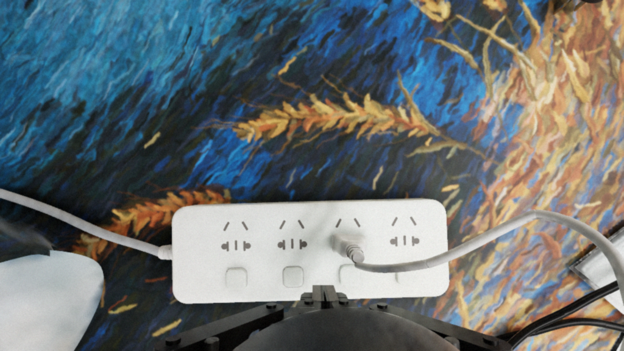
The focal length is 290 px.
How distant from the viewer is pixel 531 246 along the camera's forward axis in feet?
0.80

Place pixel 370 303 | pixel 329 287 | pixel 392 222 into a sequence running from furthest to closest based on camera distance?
pixel 370 303, pixel 392 222, pixel 329 287

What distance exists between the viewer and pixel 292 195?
246 millimetres

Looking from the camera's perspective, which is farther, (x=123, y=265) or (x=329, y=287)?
(x=123, y=265)

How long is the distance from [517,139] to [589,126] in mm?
63

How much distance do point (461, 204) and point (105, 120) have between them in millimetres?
313

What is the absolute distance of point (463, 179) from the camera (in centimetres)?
24.7

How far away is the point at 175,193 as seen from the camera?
246mm

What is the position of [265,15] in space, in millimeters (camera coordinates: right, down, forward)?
(-40, -139, 251)

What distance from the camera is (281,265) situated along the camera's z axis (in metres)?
0.21

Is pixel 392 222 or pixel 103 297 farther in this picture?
pixel 103 297

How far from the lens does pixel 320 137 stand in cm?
24.8

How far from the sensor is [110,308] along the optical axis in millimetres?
243

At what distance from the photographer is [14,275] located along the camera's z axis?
0.703 ft

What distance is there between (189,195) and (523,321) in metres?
0.30

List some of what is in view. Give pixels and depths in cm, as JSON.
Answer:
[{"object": "light grey power cable", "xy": [31, 202], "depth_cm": 23.3}, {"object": "white power cord plug", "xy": [347, 242], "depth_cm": 19.2}, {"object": "black power cord", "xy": [550, 322], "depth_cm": 22.6}]

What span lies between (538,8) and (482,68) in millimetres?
72

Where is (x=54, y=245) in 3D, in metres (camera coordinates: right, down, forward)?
(-0.214, 0.059, 0.241)
